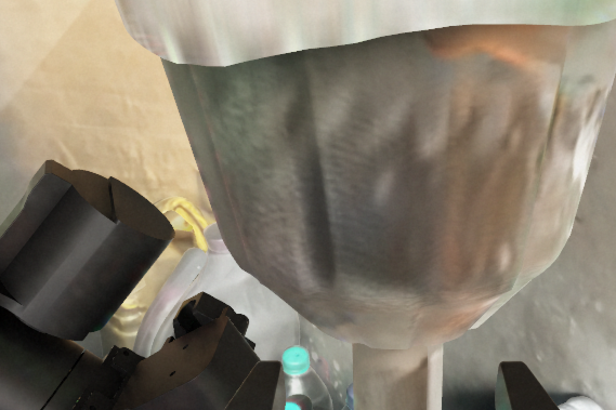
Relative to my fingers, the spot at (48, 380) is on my left.
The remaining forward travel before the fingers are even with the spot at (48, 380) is 130 mm.
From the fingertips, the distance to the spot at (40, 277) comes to 235 mm.
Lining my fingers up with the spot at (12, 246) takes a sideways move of 165 mm to the left.
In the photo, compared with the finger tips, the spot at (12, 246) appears higher.
